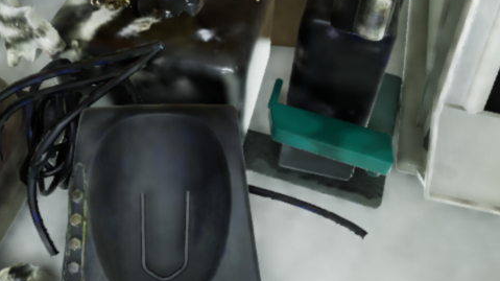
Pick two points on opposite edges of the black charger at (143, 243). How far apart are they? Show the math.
True size ≈ 7.3 cm
Edges: (64, 243), (255, 243)
Apparent size = 255 − 64 = 191 px
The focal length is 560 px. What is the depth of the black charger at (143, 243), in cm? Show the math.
Distance = focal length × true size / apparent size = 560 × 7.3 / 191 = 21.4 cm
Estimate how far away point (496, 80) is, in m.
0.279
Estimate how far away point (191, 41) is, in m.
0.256
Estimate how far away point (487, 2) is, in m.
0.202
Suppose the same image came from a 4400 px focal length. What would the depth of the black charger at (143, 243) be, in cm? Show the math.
Distance = focal length × true size / apparent size = 4400 × 7.3 / 191 = 168.2 cm
